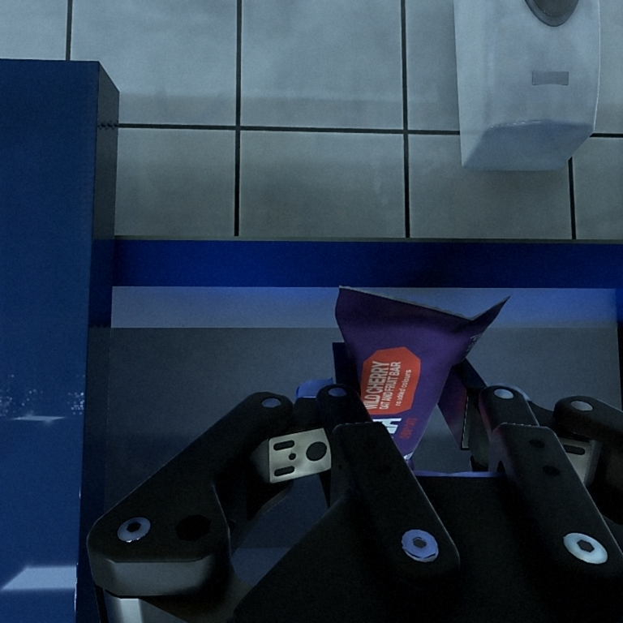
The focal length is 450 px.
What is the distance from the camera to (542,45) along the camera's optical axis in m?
0.46

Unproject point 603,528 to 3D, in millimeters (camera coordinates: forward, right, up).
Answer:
(72, 47, -35)

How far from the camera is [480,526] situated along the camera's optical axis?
3.19 inches

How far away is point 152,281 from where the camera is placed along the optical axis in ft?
0.56

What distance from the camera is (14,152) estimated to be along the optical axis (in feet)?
0.50

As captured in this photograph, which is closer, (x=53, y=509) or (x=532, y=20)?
(x=53, y=509)

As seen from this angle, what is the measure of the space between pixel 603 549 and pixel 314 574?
0.04 meters

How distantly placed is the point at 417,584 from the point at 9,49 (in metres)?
0.70

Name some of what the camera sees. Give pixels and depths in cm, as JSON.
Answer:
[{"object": "purple snack bar", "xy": [395, 384], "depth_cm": 15.2}]

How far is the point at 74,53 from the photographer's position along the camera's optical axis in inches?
21.23

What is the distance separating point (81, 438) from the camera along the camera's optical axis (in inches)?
5.72

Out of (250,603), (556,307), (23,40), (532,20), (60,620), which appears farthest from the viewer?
(23,40)

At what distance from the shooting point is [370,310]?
13.1cm

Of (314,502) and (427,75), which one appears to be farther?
(427,75)

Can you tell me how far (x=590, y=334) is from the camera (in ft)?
1.70

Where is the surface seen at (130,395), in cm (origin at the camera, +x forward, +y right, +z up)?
(49.1, -19.7, -9.1)

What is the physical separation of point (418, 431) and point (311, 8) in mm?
566

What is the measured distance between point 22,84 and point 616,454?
21.3cm
